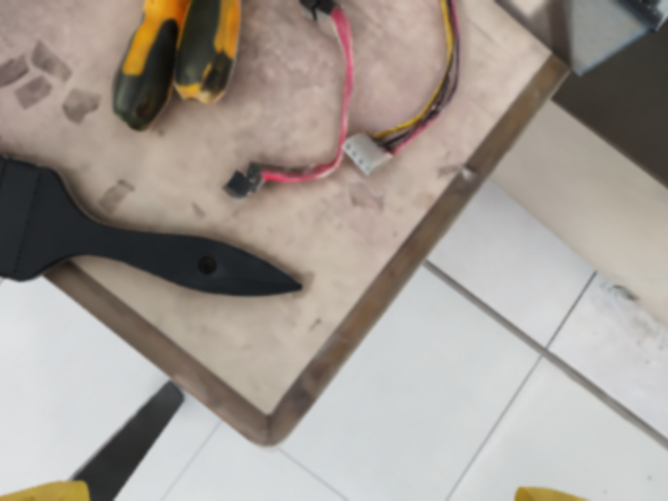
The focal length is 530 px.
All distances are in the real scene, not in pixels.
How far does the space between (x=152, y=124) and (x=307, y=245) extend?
4.27 inches

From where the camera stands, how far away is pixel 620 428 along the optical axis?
3.220 feet

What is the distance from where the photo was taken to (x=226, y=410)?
28.8 cm

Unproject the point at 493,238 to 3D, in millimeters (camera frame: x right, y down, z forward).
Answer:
(282, -21, 949)

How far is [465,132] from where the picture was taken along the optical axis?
0.31m

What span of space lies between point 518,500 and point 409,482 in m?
0.91

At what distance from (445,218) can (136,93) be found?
178 mm

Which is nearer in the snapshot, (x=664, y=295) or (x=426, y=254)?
(x=426, y=254)

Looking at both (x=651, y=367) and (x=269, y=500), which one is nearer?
(x=269, y=500)

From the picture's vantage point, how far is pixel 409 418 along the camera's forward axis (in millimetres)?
928

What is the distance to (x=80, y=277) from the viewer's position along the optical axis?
0.924 feet

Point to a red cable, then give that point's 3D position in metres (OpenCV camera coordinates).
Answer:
(338, 27), at (0.002, -0.114, 0.270)

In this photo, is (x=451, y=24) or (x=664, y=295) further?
(x=664, y=295)

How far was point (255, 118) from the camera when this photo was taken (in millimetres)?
294

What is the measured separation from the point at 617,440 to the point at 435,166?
90.2cm

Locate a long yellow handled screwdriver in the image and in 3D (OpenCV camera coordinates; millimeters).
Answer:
(215, 54), at (-59, -98, 261)

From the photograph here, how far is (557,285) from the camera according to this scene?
0.96 metres

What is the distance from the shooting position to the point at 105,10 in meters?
0.29

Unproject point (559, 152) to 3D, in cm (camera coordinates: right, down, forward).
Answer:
(28.2, -12.3, 67.7)
